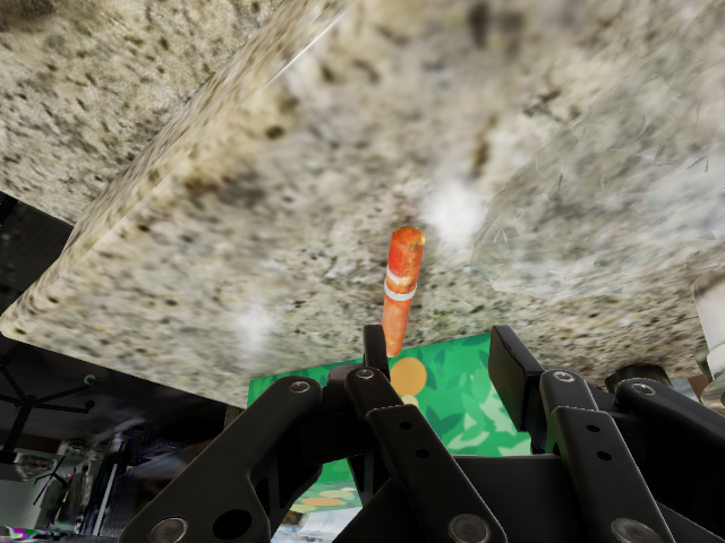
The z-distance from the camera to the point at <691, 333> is 35.0 cm.
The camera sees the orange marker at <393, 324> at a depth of 28.0 cm.
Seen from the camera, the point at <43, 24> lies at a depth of 25.0 cm.
